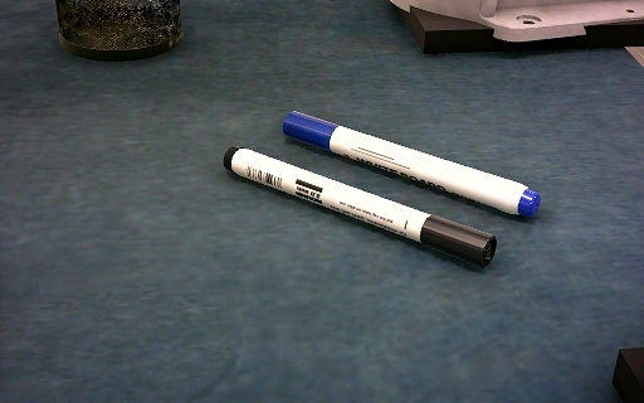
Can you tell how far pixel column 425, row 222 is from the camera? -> The camera depth at pixel column 425, row 222 is 454 mm.
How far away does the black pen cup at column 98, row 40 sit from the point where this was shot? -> The estimated depth of the black pen cup at column 98, row 40 from the camera is 663 mm.
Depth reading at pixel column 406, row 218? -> Pixel column 406, row 218 lies at roughly 459 mm from the camera.
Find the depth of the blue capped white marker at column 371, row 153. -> The blue capped white marker at column 371, row 153 is at a depth of 518 mm.
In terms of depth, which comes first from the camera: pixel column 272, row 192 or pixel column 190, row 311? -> Between pixel column 190, row 311 and pixel column 272, row 192, the nearer to the camera turns out to be pixel column 190, row 311.
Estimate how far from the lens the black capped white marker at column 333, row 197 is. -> The black capped white marker at column 333, row 197 sits 478 mm from the camera.
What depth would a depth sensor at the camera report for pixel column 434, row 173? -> In camera coordinates, pixel column 434, row 173 has a depth of 500 mm.
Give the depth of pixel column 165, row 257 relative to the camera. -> From the look of it, pixel column 165, row 257 is 450 mm from the camera.
